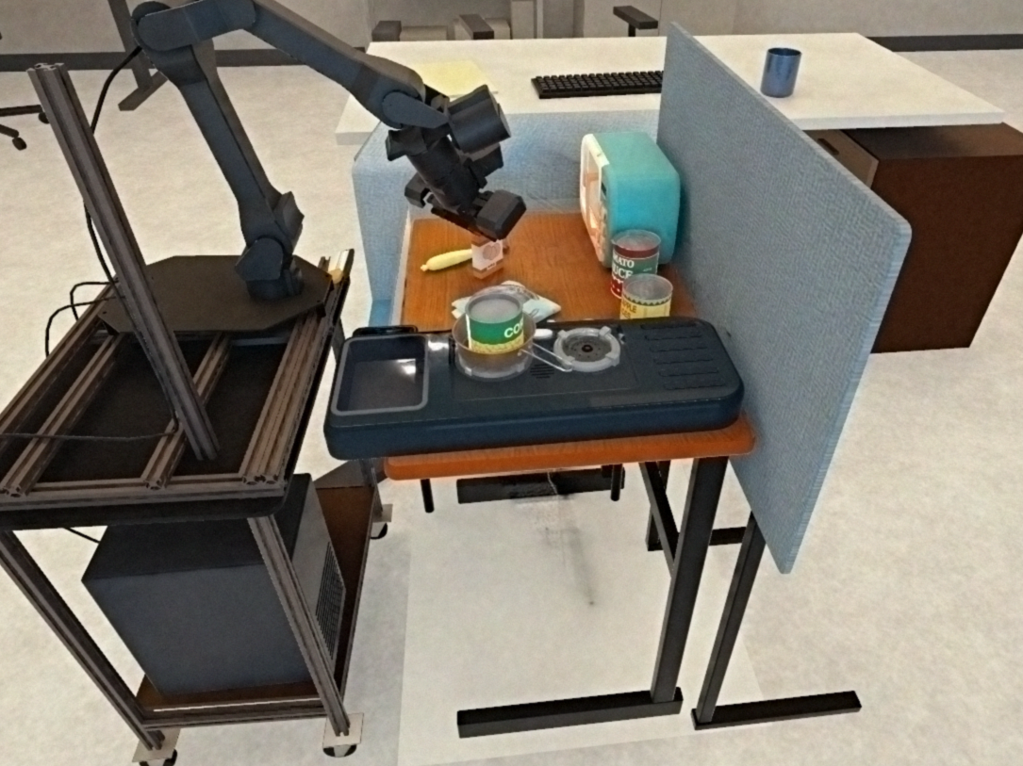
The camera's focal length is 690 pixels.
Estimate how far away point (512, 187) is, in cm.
126.2
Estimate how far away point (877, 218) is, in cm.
53.8
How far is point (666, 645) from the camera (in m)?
1.063
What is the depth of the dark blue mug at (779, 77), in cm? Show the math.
Physical size ≈ 12.3 cm
Edges: (775, 97), (785, 48)
Size in the image = √((785 - 775)² + (97 - 48)²) = 50 px
Depth = focal length · physical size / size in the image = 690 · 12.3 / 50 = 169.7 cm
